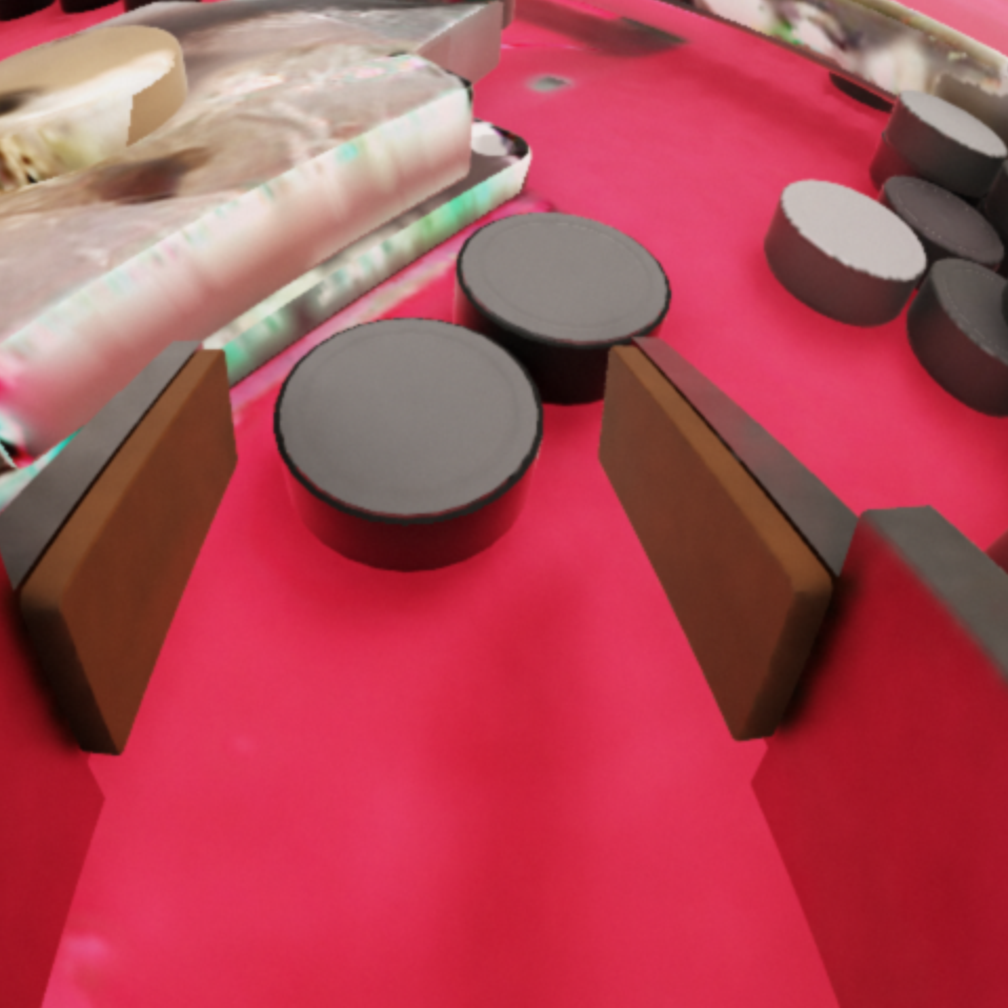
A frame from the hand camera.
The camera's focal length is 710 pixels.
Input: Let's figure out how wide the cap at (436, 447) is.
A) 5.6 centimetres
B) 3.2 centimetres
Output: B
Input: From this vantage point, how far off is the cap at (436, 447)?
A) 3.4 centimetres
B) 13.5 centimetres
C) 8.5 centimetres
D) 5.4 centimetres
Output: C
